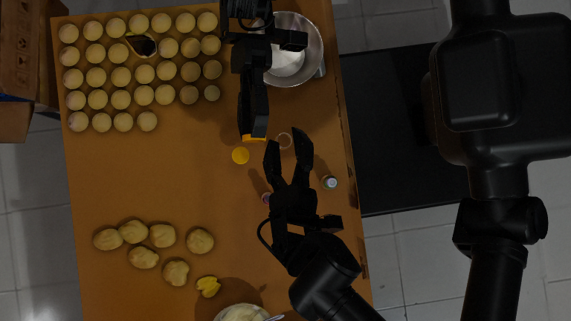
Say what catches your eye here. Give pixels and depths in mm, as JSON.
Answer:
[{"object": "dough ball", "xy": [117, 54], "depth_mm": 1316}]

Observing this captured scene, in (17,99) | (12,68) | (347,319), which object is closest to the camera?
(347,319)

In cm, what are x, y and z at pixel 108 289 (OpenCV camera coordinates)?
(-45.0, 32.7, 132.6)

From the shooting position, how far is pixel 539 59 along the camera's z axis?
34.76 inches

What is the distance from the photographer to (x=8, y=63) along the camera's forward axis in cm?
126.7

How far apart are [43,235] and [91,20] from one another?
1042mm

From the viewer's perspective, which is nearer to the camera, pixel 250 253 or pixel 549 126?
pixel 549 126

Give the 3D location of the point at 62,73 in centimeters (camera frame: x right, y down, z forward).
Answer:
(-57.0, -22.1, 133.3)

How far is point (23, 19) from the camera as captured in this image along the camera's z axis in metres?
1.303

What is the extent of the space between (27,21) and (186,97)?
0.440 m

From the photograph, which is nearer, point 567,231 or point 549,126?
point 549,126

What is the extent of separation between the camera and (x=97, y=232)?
1.328 metres

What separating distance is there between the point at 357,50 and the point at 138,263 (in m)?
1.281

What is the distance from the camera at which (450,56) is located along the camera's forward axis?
2.660ft

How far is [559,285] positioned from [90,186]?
190.8cm

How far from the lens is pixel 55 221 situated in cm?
203.0

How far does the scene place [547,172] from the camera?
2196mm

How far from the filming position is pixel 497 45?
0.771m
